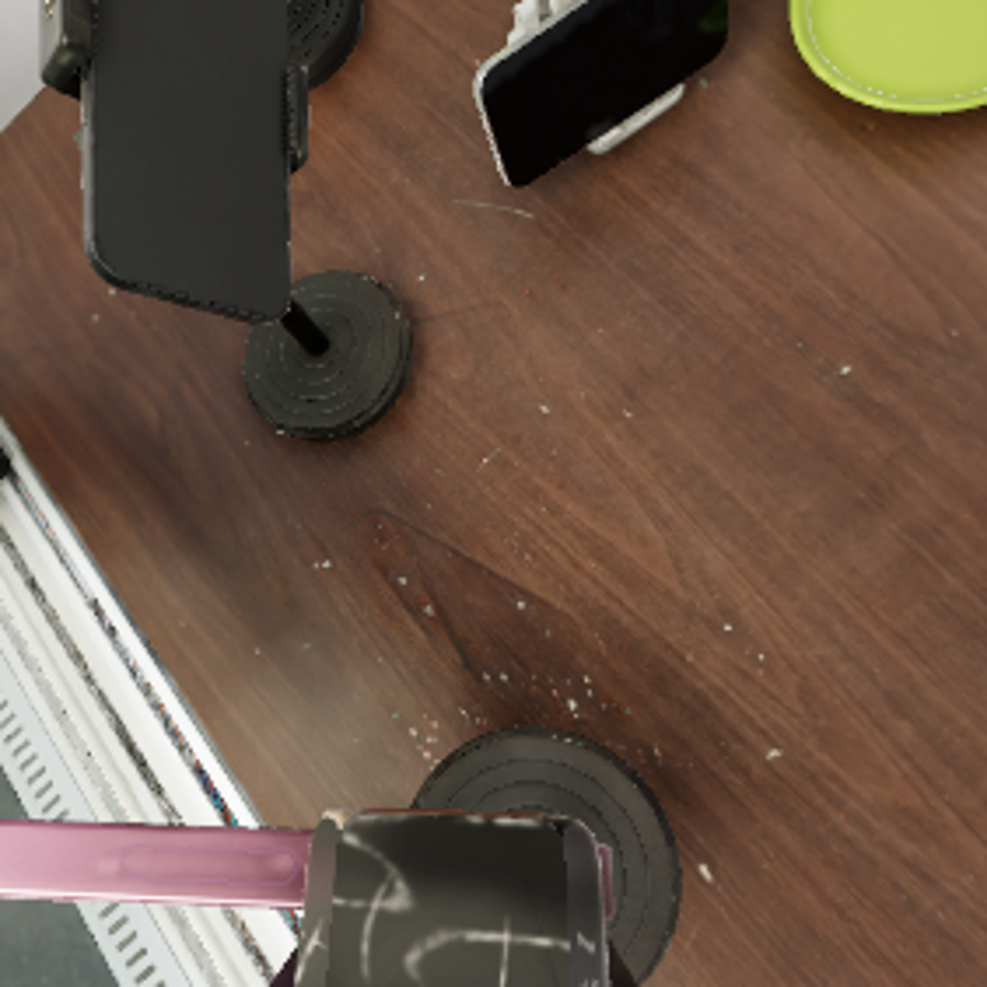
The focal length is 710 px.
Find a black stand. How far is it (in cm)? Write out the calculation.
Location: (355, 365)
Opposite edges: (269, 423), (391, 292)
Span in the image = sqrt((391 - 269)^2 + (423 - 292)^2) = 179 px
True span ≈ 11.3 cm
Depth = focal length * true span / span in the image = 710 * 11.3 / 179 = 44.8 cm
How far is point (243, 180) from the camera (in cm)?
25.2
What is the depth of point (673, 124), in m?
0.43
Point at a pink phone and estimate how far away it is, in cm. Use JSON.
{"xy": [159, 873], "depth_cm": 7.3}
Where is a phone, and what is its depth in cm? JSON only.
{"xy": [544, 71], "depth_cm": 38.3}
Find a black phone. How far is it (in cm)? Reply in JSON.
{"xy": [194, 57], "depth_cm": 24.0}
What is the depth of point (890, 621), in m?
0.36
